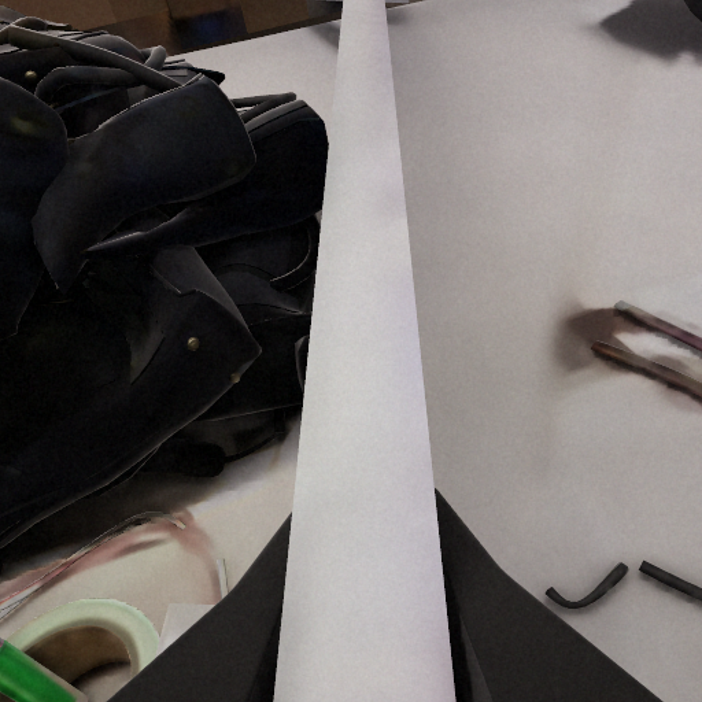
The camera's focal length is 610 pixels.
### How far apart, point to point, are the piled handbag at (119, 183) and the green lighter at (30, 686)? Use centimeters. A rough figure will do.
Best guess: 33 centimeters.

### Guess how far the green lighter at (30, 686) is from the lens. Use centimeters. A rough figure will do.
Depth: 35 centimeters.

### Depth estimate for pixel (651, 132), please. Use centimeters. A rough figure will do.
Pixel (651, 132) sits about 85 centimeters away.

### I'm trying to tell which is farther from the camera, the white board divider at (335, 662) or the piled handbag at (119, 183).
The piled handbag is further.

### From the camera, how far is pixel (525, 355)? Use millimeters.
Maybe 551 millimeters.

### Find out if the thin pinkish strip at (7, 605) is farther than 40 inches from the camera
No

